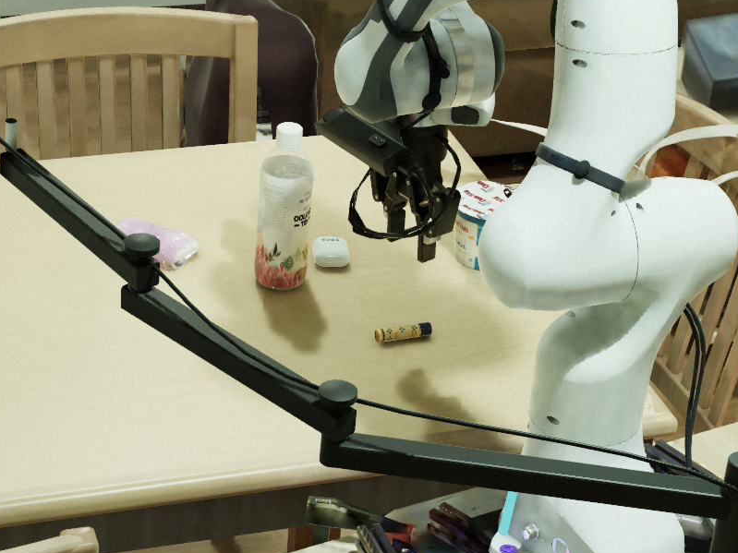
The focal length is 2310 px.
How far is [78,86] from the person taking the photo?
327.2cm

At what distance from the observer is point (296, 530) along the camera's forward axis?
10.453 feet

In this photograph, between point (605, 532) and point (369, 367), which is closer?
point (605, 532)

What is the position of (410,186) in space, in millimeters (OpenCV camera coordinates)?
(47, -103, 2622)

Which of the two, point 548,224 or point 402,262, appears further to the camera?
point 402,262

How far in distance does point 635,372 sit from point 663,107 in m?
0.26

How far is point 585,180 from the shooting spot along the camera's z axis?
2.07m

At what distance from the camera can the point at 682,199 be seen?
2.13 metres

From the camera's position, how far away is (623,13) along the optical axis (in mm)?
2028

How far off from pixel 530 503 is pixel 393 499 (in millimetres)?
389

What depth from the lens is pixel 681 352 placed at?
3.16m

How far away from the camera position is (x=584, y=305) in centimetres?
212.8

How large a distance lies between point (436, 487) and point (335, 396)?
90.2 centimetres

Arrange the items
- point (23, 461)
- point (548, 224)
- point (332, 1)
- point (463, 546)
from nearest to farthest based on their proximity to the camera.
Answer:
point (548, 224), point (463, 546), point (23, 461), point (332, 1)

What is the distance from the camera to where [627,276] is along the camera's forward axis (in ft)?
6.93

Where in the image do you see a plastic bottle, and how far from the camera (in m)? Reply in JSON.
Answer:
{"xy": [281, 182], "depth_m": 2.751}

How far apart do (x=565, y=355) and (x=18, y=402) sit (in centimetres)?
70.1

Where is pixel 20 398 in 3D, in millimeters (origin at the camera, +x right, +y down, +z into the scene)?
(-390, 137, 2582)
